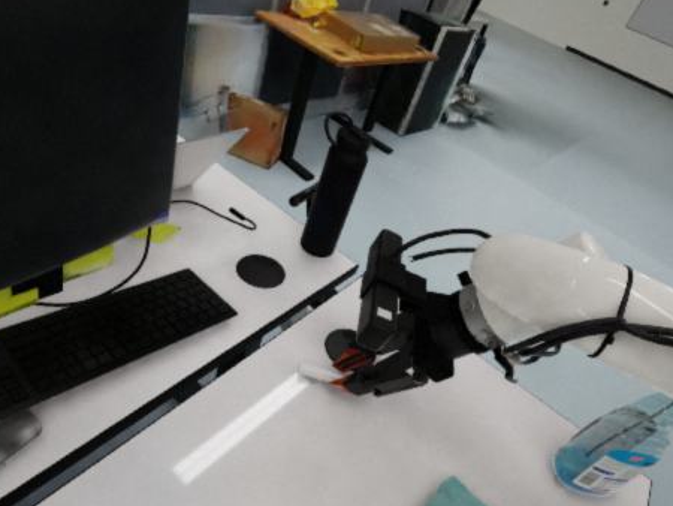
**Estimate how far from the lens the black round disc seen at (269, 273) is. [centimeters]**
Somewhere near 86.5 centimetres.

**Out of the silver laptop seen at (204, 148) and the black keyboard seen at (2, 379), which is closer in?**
It looks like the black keyboard is nearer.

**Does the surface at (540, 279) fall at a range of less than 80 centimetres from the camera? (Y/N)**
Y

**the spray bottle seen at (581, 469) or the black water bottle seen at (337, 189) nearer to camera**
The spray bottle, by the look of it.

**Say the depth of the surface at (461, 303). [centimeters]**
Looks like 55.6 centimetres.

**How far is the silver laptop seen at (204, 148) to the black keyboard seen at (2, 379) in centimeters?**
That's roughly 45.5 centimetres.

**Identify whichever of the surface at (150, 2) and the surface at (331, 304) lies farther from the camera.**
The farther one is the surface at (331, 304).

